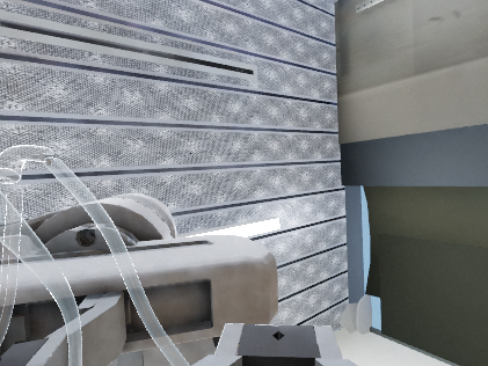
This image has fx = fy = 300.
is the gripper right of point (101, 338)
Yes or no?
Answer: yes
Estimate how far point (179, 293) sits to the left or right of the gripper tips. In centimeters, please. Tell me briefly.
Answer: 4.6 centimeters to the left, approximately.
Would moving the gripper 9 centimeters in its pointing direction leave it still before point (179, 293)? Yes or no?
Answer: no
How far do I shift left or right to line up with point (78, 287)? In centimeters, please. Answer in a sentence.
Answer: My estimate is 8.1 centimeters to the left.
How far away does point (101, 338) sit from the point where this was shot? In centimeters, please. Tell me briefly.
Answer: 10.8 centimeters, roughly.
How far up or down in the gripper frame must the TCP shift to be aligned with point (78, 287)? In centimeters, please. Answer in a sentence.
Answer: It's 0.3 centimeters up.
